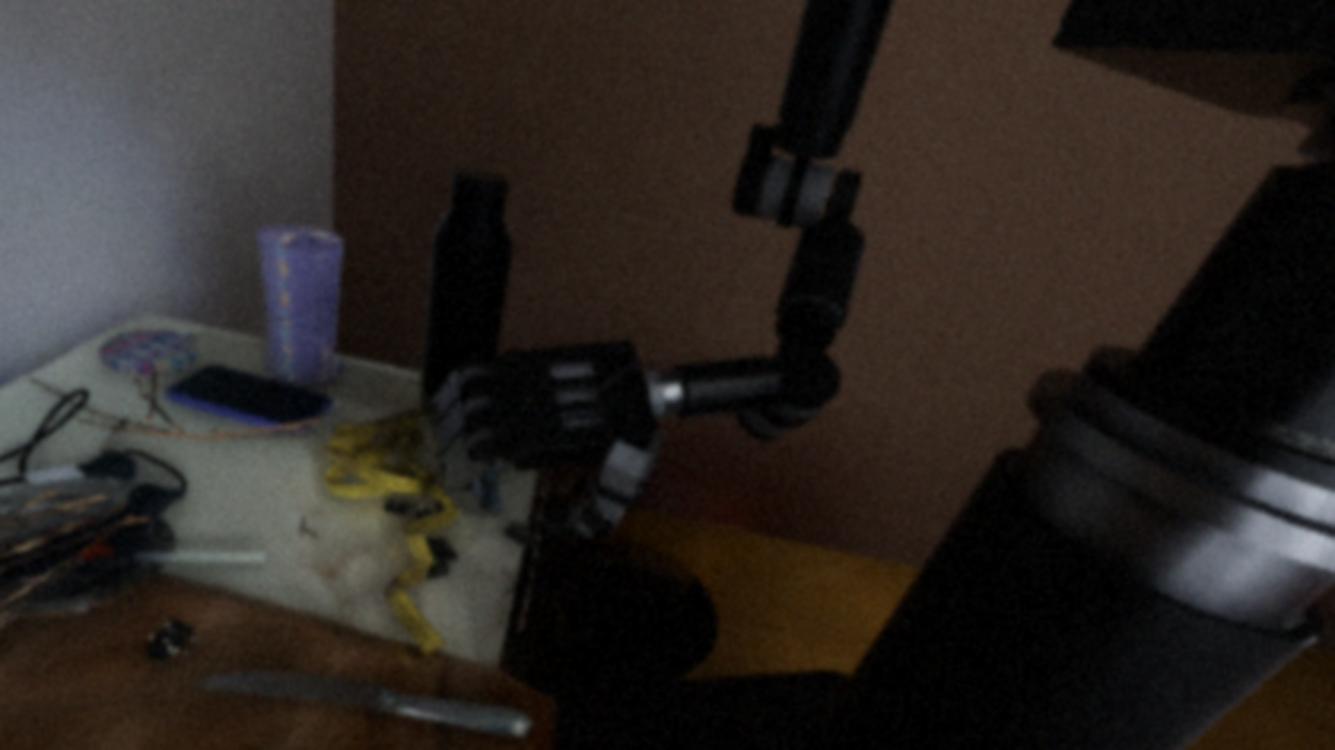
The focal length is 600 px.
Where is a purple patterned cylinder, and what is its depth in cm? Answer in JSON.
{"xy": [294, 268], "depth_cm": 66.9}
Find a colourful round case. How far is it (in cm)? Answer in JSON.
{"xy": [119, 357], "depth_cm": 68.5}
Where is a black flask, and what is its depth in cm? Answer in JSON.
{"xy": [481, 252], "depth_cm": 64.2}
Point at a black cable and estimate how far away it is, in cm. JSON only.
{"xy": [116, 471], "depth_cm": 53.6}
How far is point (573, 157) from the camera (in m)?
1.332
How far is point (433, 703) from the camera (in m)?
0.415
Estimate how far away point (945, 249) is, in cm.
139.5
